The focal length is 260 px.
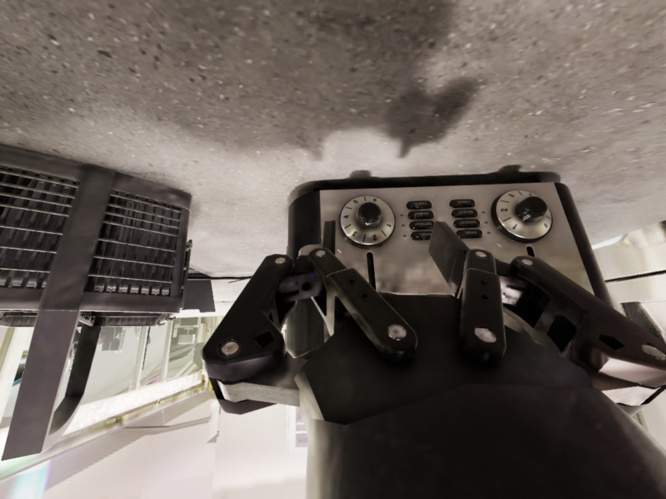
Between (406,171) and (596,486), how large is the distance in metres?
0.24

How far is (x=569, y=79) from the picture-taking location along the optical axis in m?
0.16

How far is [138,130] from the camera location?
18.4cm

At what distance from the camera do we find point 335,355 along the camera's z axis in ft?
0.25

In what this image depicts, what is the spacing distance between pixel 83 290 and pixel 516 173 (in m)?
0.39

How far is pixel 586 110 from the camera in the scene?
183mm

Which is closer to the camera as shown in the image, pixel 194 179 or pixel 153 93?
pixel 153 93

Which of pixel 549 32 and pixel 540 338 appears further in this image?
pixel 549 32

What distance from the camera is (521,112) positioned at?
18.3 cm

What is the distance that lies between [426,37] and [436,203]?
5.22 inches

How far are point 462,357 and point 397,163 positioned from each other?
19.2 cm

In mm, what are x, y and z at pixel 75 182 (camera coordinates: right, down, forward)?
(-209, -54, 208)

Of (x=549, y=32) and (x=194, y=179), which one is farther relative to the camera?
(x=194, y=179)

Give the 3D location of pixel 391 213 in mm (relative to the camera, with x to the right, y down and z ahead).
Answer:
(52, -32, 227)

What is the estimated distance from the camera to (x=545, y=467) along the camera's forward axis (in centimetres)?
3.3

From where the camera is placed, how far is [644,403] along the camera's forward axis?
0.08 metres

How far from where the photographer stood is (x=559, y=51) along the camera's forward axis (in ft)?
0.47
